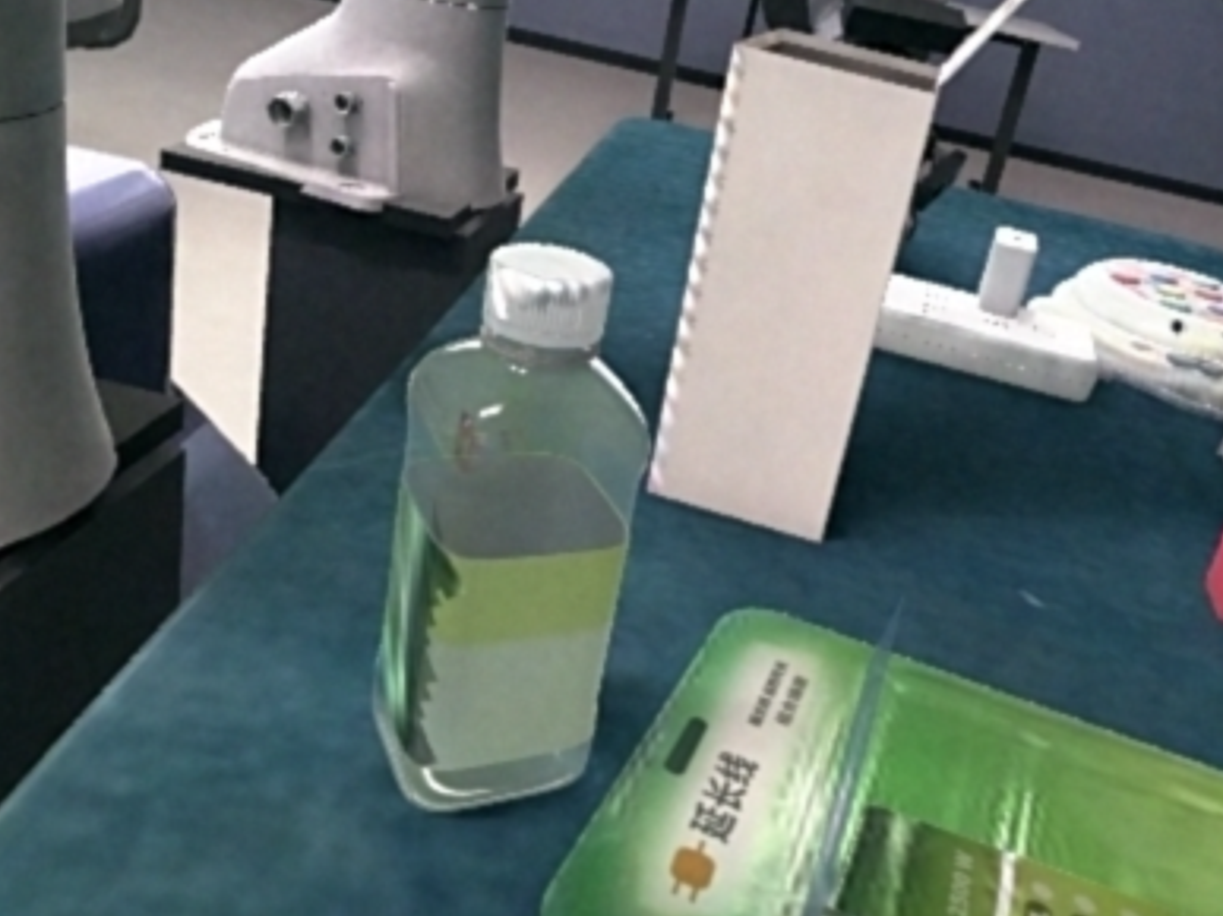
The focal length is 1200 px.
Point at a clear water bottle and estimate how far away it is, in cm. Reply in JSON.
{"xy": [475, 548], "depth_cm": 30.8}
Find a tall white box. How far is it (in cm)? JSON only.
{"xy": [788, 137], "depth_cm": 48.1}
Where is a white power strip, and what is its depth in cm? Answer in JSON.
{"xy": [1057, 349], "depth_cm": 78.8}
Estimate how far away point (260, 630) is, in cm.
40.1
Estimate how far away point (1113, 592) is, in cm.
55.8
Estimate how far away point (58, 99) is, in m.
0.393
